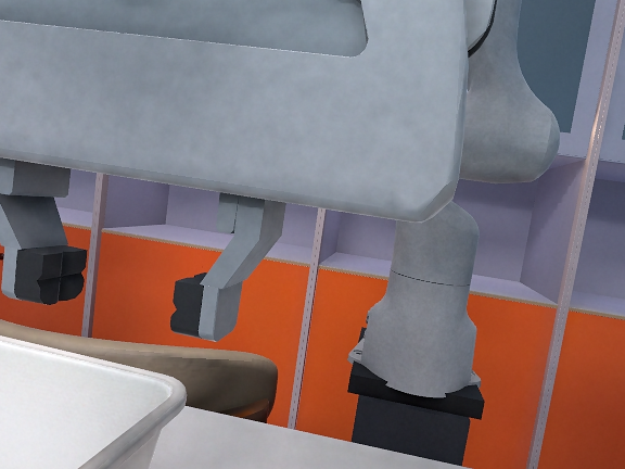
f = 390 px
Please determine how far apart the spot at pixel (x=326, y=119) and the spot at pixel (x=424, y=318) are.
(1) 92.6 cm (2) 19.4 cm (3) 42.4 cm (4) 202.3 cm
3
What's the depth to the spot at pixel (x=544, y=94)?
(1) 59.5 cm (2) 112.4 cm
2
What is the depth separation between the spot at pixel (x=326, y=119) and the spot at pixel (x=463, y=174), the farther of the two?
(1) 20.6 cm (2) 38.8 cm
2
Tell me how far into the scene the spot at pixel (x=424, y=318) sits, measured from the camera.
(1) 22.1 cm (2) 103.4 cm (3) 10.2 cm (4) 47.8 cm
4
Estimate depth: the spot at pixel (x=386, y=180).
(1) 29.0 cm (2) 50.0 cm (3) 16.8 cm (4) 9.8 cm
4
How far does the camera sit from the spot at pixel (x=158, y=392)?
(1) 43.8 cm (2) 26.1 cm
2
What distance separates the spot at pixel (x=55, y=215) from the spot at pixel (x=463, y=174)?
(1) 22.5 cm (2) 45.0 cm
2
